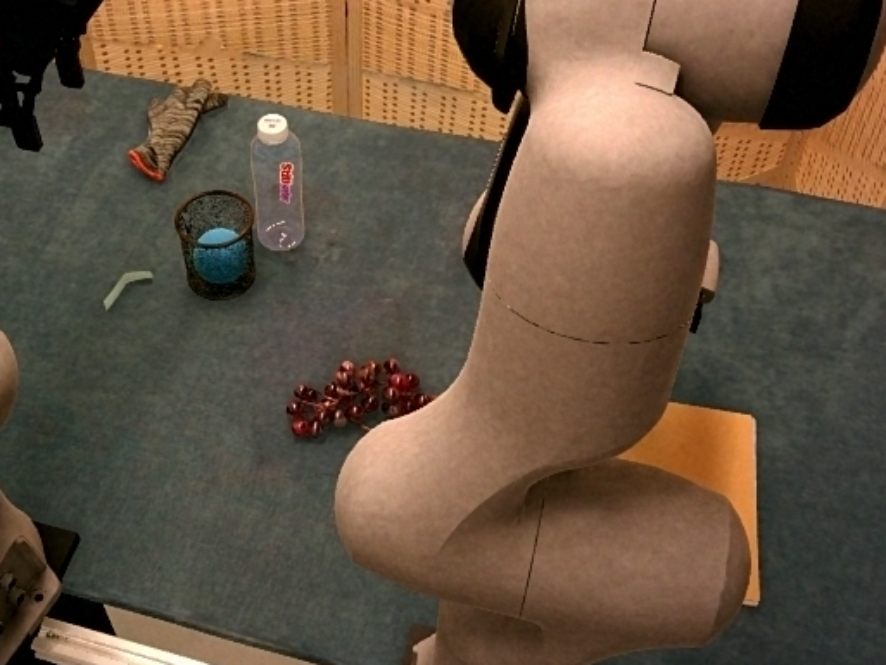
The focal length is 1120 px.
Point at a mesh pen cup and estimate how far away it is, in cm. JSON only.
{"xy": [244, 285], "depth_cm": 127.5}
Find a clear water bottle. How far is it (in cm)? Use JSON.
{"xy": [270, 163], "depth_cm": 121.0}
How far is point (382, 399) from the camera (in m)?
1.15
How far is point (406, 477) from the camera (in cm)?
66.6
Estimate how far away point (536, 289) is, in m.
0.55
